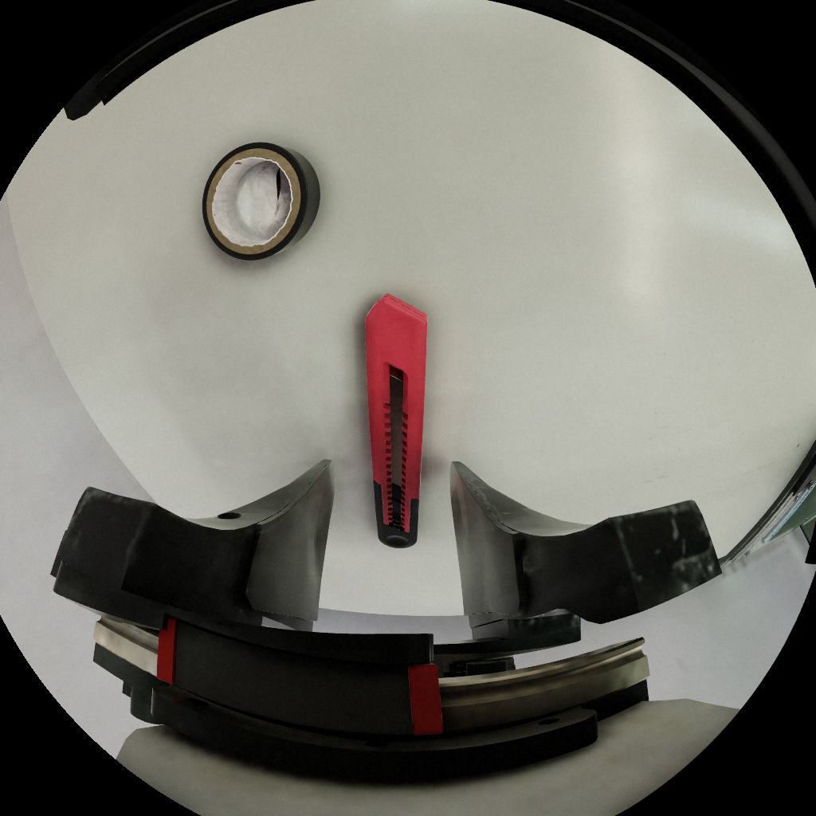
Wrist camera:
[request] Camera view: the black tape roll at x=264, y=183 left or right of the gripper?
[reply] The side of the gripper that the black tape roll at x=264, y=183 is on is the left.
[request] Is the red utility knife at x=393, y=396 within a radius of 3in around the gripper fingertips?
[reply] yes
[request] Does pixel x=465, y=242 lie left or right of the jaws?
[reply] Relative to the end effector, pixel x=465, y=242 falls on the right.
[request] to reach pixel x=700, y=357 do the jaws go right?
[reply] yes
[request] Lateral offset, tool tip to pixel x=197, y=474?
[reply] The lateral offset of pixel x=197, y=474 from the gripper fingertips is 14.6cm to the left.
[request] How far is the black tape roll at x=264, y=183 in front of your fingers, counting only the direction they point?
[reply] The approach-axis offset between the TCP and the black tape roll at x=264, y=183 is 3.2cm.
